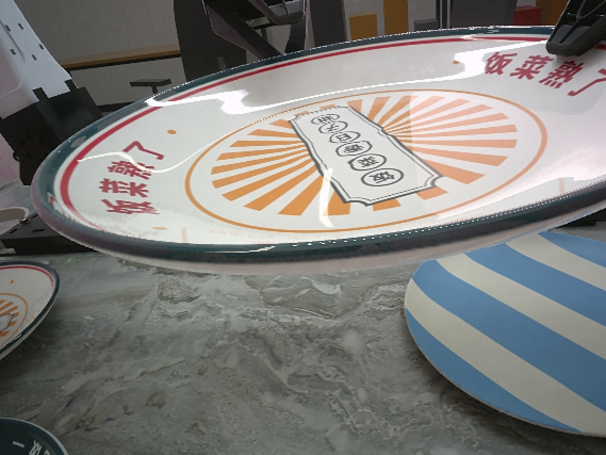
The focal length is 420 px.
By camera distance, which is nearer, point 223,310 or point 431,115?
point 431,115

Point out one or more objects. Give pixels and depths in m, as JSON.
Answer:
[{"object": "white plate", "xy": [357, 109], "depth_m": 0.190}, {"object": "blue striped plate", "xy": [569, 306], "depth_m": 0.294}]

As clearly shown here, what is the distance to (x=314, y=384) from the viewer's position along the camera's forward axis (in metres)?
0.282

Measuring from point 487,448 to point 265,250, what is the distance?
22.3cm

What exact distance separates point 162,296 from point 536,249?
33.8 cm

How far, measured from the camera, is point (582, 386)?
239 millimetres

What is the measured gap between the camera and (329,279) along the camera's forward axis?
0.380 m

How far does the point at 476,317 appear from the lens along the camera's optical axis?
0.301 meters

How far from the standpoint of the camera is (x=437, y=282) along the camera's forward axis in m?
0.341

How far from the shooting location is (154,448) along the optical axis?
0.861 ft

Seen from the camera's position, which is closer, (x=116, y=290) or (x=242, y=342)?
(x=242, y=342)

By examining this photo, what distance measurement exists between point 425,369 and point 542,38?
0.666 feet

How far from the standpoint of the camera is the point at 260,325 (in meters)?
0.343

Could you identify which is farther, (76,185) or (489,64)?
(489,64)

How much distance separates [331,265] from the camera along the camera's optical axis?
6.5 cm

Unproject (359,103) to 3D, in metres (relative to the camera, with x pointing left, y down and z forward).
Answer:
(-0.027, -0.058, 0.197)

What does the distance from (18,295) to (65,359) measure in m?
0.124

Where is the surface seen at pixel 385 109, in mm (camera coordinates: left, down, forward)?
(-36, -52, 183)
